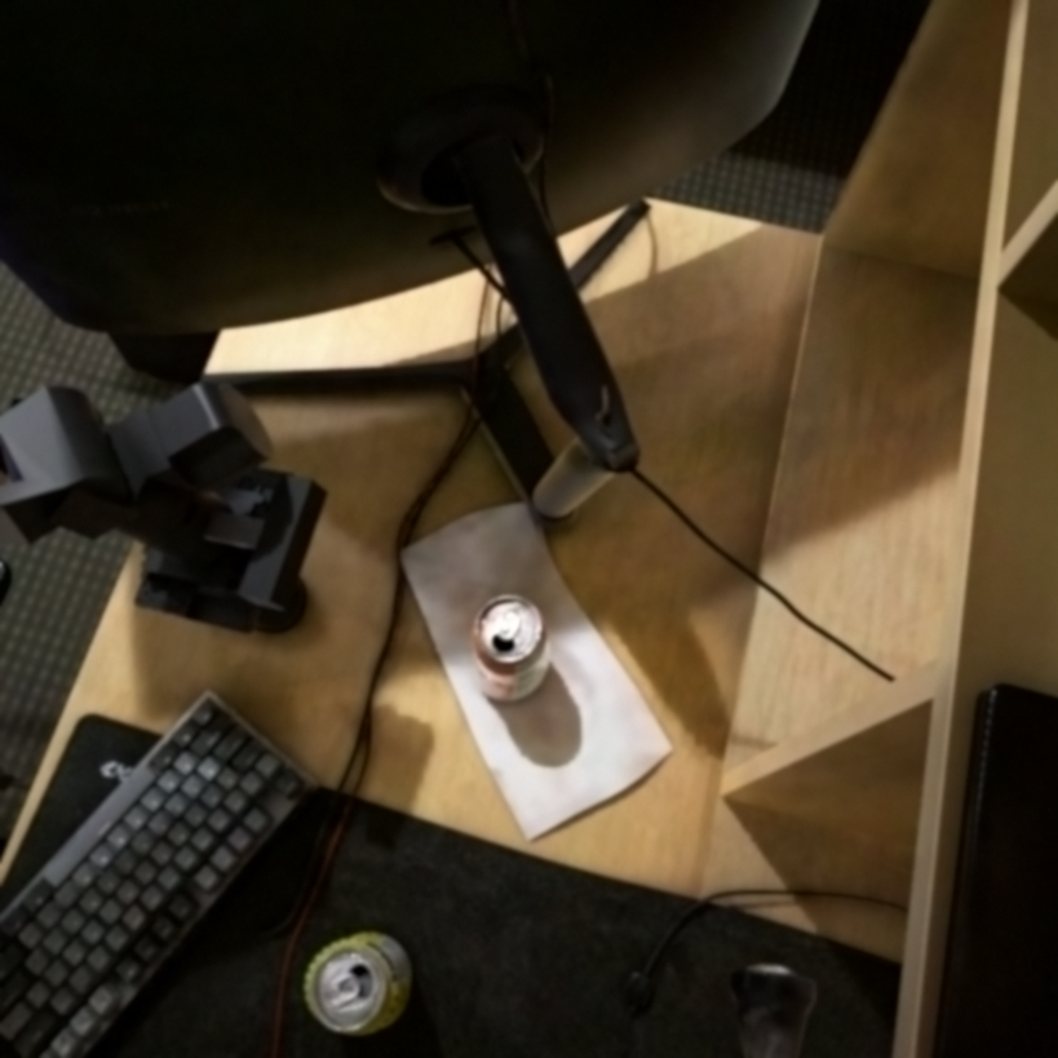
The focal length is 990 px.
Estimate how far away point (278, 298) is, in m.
0.828
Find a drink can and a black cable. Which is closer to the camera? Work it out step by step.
Drink can: at (511, 626), depth ≈ 79.5 cm
Black cable: at (657, 493), depth ≈ 68.9 cm
Depths: 68.9 < 79.5
Closer: black cable
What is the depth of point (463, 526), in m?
0.943
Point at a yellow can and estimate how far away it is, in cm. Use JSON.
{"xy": [360, 996], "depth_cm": 69.9}
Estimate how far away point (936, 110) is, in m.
0.858
